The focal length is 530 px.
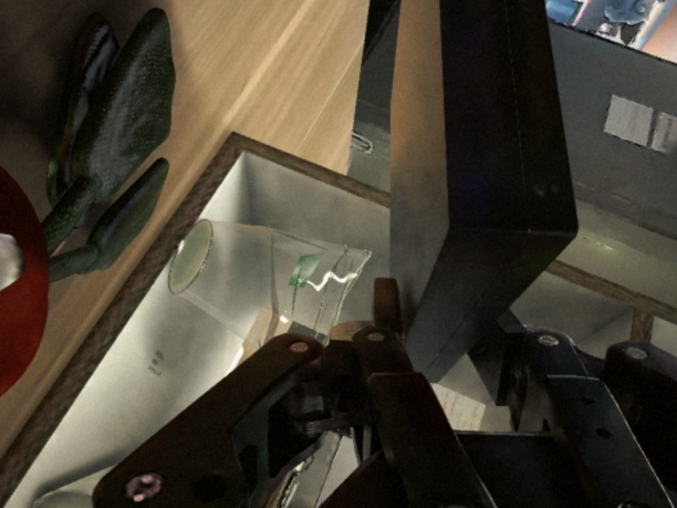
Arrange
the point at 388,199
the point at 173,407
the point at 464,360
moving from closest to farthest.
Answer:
the point at 388,199 < the point at 173,407 < the point at 464,360

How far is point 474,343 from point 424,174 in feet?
0.195

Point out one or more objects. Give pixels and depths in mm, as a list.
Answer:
- clear cup (315,280): 317 mm

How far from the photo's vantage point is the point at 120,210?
0.695ft

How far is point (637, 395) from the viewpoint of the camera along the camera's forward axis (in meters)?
0.118

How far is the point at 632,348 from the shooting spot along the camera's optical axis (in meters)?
0.123

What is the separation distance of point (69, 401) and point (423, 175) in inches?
10.03

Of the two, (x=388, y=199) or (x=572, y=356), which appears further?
(x=388, y=199)

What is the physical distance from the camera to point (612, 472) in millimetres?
80

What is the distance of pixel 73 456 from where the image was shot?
0.312 metres

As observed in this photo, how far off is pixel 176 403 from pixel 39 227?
13.96 inches

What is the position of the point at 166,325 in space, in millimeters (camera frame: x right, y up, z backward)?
(-121, -50, -370)

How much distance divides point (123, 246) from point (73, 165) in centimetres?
8.9

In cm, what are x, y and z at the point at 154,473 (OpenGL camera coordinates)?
(-2.9, -3.5, -8.4)

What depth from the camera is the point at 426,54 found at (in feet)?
0.396

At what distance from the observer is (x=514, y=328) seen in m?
0.137

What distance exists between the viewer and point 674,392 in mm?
110

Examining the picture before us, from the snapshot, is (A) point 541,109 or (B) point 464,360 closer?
(A) point 541,109
